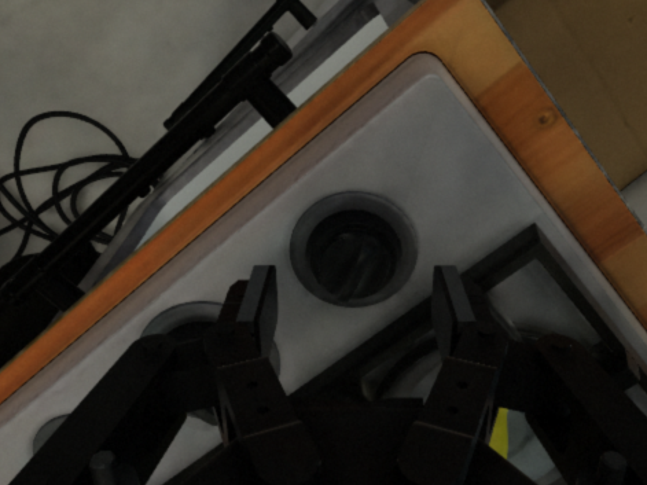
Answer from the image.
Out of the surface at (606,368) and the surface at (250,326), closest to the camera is the surface at (250,326).
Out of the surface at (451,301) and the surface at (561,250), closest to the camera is the surface at (451,301).
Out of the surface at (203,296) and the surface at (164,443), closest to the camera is the surface at (164,443).
